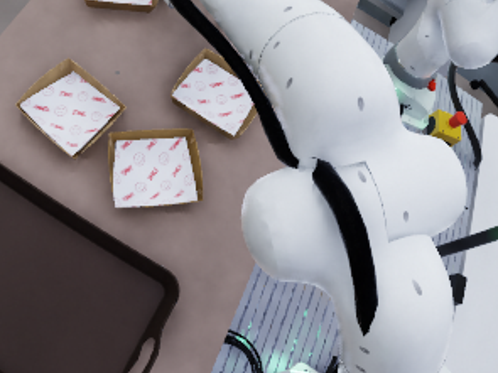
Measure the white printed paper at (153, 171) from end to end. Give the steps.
Real size ≈ 13.1 cm
Opposite edges: (113, 174), (192, 170)
Size in pixels = √((192 − 113)² + (174 − 170)²) = 79 px
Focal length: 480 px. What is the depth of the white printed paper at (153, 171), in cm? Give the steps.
Distance = focal length × real size / size in pixels = 480 × 13.1 / 79 = 79.6 cm
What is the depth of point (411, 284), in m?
0.375
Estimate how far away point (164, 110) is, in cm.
82.0
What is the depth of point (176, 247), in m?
0.756
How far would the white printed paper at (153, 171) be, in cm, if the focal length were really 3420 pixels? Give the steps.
Distance = focal length × real size / size in pixels = 3420 × 13.1 / 79 = 567.1 cm
